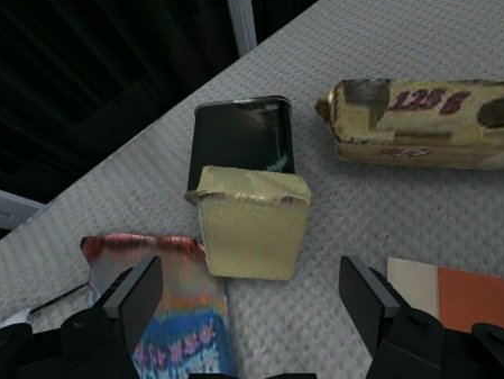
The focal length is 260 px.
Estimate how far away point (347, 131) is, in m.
0.206
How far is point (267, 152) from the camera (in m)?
0.196
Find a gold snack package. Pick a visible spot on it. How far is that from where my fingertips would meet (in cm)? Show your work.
Where the fingertips would meet: pixel (250, 267), depth ≈ 12.8 cm
Gold snack package: pixel (363, 118), depth ≈ 20.8 cm
Forward = object depth - fingertip depth = 20.8 - 12.8 = 8.0 cm
Right of the fingertips ≈ 9.2 cm
Down from the fingertips ≈ -9.2 cm
Straight-line distance = √(forward² + right² + down²) = √(8.0² + 9.2² + (-9.2)²) = 15.3 cm
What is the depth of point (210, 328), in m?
0.194
